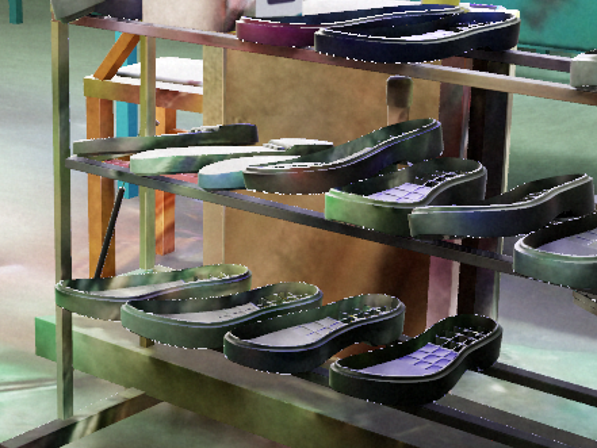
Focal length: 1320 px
which of the spot at [244, 207] and the spot at [470, 218] does the camera see from farther away
Answer: spot at [244, 207]
Which object, the spot at [138, 160] or the spot at [386, 54], has more distance to the camera?
Answer: spot at [138, 160]
does the camera sit more than 3 m from the spot at [354, 99]
Answer: No
Is distance camera to the spot at [588, 202] smaller than 2 m?
Answer: Yes
Quick check: how far is the spot at [354, 99] from the spot at [244, 207]? Give it in metres. Leave out the unit.
Answer: 0.49
Range to the spot at [30, 413]? Give it in metres. Leave out the unit.
Answer: 2.19
How far from the spot at [588, 202] is the spot at [386, 54]? Give it in metres. Leave out the unit.
Answer: 0.32
